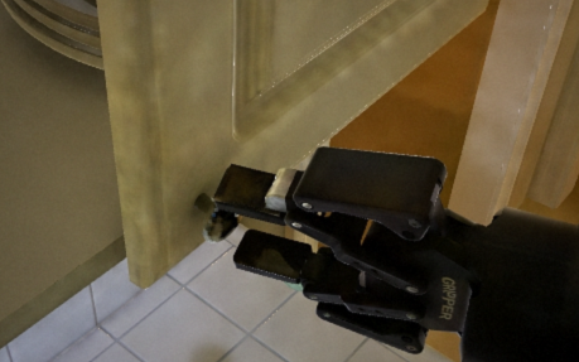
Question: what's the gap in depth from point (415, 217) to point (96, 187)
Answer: 137 millimeters

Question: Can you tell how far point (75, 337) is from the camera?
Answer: 955 millimeters

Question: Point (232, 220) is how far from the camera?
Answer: 405 millimeters

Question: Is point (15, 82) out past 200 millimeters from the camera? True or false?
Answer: true

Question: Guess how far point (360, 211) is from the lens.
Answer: 330 millimeters

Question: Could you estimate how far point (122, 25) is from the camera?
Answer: 317 millimeters

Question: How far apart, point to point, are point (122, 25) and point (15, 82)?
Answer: 231 millimeters

